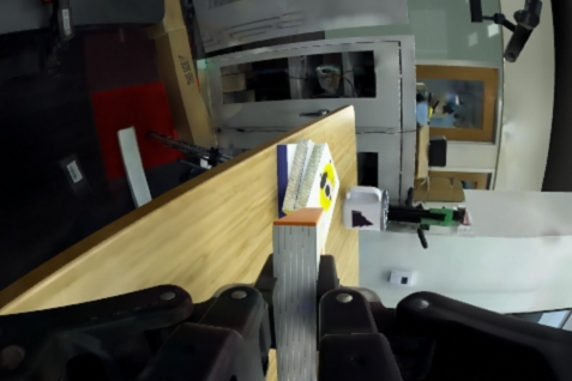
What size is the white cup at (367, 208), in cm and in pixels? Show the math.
Real size ≈ 9.3 cm
Edges: (341, 206), (387, 210)
Apparent size = √((387 - 341)² + (210 - 206)²) = 46 px
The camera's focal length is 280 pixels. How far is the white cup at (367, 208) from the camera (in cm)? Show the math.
Depth = focal length · real size / apparent size = 280 · 9.3 / 46 = 56.6 cm
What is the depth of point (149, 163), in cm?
104.9
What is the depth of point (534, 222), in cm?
105.8
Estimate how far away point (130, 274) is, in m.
0.124
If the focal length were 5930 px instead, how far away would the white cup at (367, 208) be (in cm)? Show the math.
Depth = focal length · real size / apparent size = 5930 · 9.3 / 46 = 1198.9 cm
